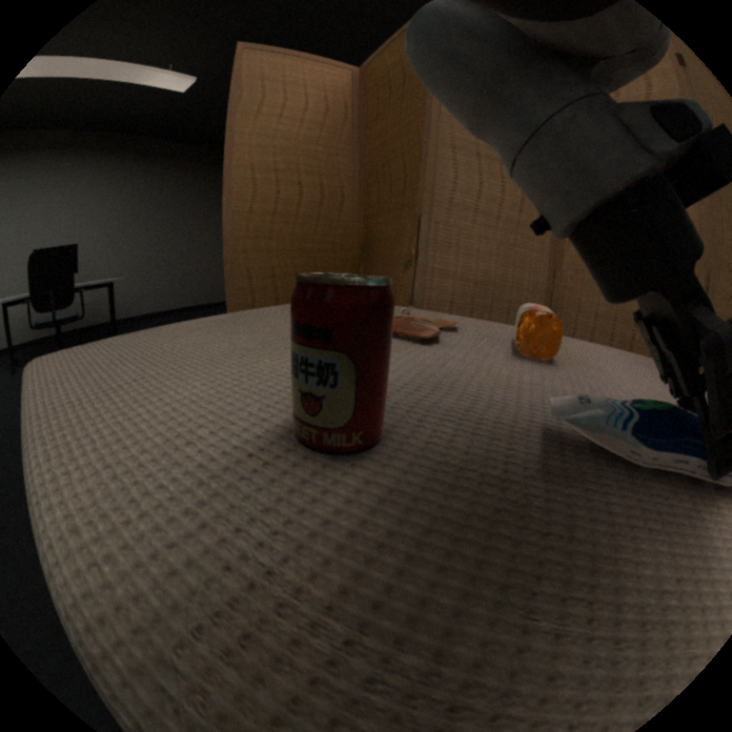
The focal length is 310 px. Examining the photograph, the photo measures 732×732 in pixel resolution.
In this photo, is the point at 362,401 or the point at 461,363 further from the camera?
the point at 461,363

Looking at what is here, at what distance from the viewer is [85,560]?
65 mm

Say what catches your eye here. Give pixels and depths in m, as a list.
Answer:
- drink bottle [537,340]: 0.356 m
- red drink can [355,401]: 0.146 m

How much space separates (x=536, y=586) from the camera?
3.09 inches

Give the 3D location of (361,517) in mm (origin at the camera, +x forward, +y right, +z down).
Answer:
(115, -2, 60)

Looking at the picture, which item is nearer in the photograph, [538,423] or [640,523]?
[640,523]

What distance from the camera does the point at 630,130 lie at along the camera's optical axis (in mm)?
77

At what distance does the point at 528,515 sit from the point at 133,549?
0.16m

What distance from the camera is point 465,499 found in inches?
4.97

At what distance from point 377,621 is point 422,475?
0.08 m

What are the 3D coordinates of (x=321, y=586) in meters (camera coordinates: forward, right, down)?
(0.082, -0.014, 0.071)

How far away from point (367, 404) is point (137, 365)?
0.25 metres

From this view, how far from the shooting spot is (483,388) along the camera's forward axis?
0.848 ft

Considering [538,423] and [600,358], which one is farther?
[600,358]

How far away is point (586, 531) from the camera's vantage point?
9.9 cm

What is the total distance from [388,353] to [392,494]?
0.07 metres

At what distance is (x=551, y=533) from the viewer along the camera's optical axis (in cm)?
10.2

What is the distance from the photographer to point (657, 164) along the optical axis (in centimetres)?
7.8
